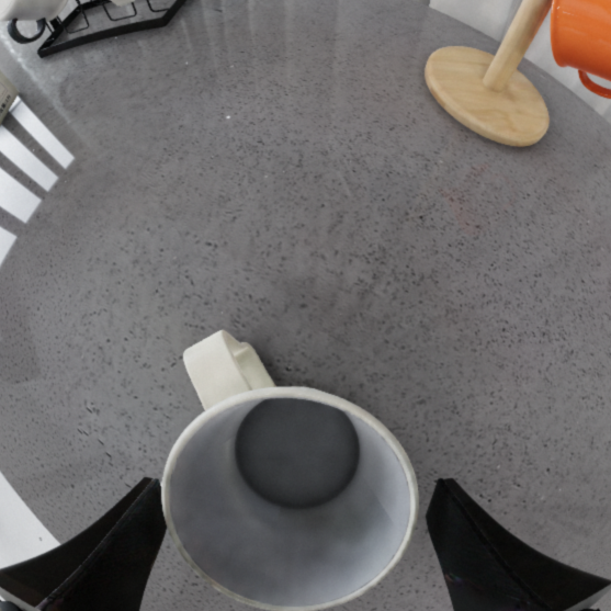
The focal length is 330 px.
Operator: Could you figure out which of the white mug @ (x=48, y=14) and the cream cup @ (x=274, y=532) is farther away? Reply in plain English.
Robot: The white mug is further.
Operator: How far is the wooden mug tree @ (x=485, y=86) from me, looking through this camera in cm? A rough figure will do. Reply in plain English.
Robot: 23 centimeters from the camera.
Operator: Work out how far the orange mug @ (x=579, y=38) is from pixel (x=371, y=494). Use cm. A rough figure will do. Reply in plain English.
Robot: Roughly 29 centimeters in a straight line.
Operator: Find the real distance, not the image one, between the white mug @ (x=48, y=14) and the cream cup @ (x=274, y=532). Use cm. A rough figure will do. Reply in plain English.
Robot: Around 57 centimeters, point to point.
